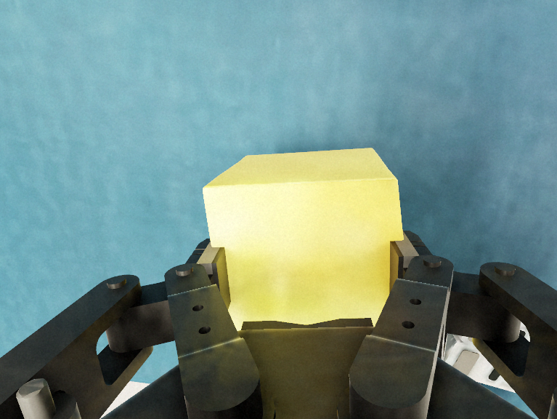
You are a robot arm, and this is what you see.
Q1. Between pixel (380, 341) and pixel (146, 273), what's closest to the camera?
A1. pixel (380, 341)

Q2. What is the true 3D distance from pixel (456, 330) to pixel (380, 341) (mm)? Just the number.
A2. 52

Q3. Hey, which is nearer the camera, pixel (327, 179) or pixel (221, 95)?
A3. pixel (327, 179)

